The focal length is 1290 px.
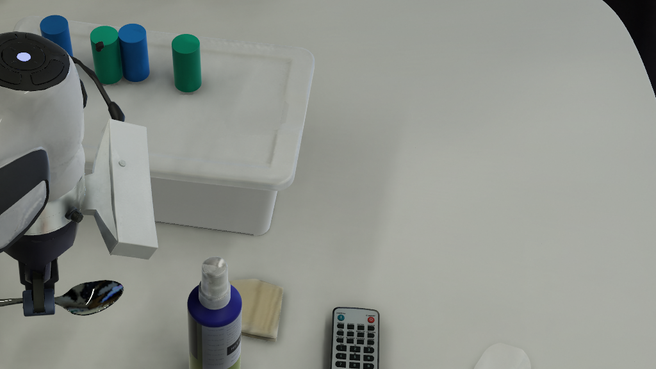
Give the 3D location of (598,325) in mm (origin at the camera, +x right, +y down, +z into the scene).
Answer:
(286, 150, 1365)

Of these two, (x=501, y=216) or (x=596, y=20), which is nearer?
(x=501, y=216)

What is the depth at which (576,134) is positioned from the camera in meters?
1.543

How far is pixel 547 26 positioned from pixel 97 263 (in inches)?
26.25

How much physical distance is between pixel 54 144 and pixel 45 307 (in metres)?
0.208

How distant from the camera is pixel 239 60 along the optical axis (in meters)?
1.418

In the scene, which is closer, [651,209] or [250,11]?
[651,209]

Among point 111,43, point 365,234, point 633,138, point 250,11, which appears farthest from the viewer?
point 250,11

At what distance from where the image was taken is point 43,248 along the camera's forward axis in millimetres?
1105

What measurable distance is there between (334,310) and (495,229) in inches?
8.82

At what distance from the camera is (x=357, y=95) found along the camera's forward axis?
1.566 metres

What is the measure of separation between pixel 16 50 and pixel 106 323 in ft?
1.457

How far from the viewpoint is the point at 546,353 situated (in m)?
1.339

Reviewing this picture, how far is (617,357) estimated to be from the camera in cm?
134.0

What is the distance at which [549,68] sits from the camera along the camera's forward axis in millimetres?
1615

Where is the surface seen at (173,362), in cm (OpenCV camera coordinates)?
(-15.6, 18.1, 130.6)

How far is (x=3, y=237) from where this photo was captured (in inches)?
38.01
